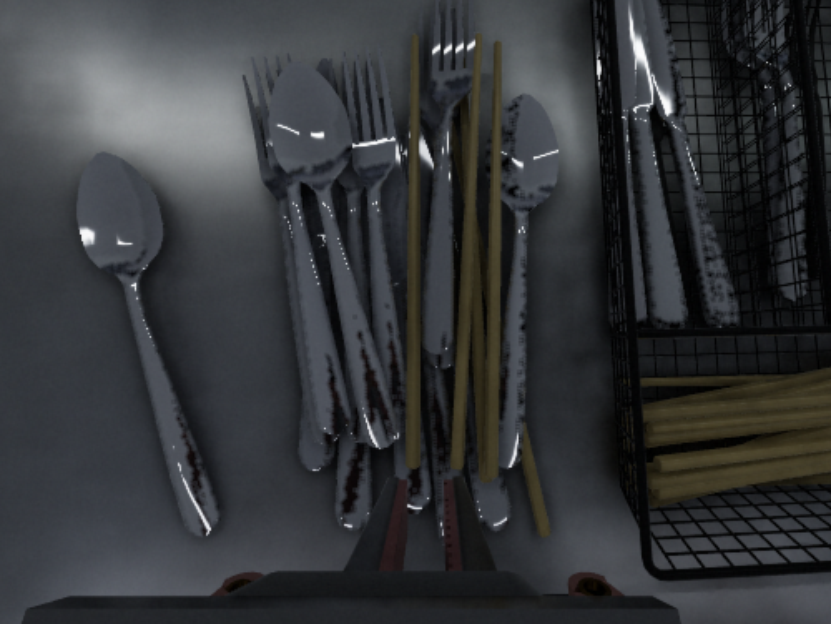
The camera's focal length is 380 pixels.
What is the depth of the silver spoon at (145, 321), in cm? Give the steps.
Physical size ≈ 19.4 cm
Opposite edges: (103, 151), (198, 535)
Size in pixels = √((198 - 103)² + (535 - 151)²) = 396 px
Depth = focal length · physical size / size in pixels = 380 · 19.4 / 396 = 18.6 cm
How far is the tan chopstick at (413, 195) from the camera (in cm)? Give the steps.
Physical size ≈ 22.0 cm
Opposite edges: (413, 35), (413, 469)
Size in pixels = 469 - 35 = 434 px
Depth = focal length · physical size / size in pixels = 380 · 22.0 / 434 = 19.3 cm
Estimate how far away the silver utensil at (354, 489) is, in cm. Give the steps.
Physical size ≈ 4.2 cm
Opposite edges: (354, 440), (354, 530)
Size in pixels = 530 - 440 = 90 px
Depth = focal length · physical size / size in pixels = 380 · 4.2 / 90 = 17.7 cm
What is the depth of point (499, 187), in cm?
19.1
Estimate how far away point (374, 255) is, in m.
0.18
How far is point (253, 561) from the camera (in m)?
0.19
